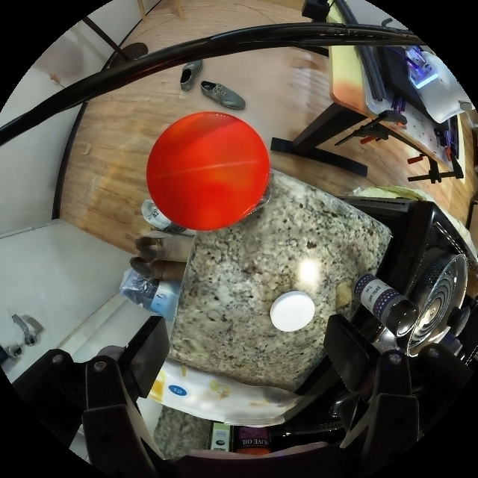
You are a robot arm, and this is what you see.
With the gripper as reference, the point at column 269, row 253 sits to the right.
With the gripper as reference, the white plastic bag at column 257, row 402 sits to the right.
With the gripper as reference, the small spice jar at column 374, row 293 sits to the right.
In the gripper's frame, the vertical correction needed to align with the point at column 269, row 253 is 0.6 inches up.
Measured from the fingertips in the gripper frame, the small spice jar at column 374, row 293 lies 6.9 inches right, 1.3 inches down and 3.8 inches forward.
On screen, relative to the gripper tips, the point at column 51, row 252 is higher.
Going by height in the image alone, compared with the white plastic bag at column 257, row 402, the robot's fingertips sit higher.
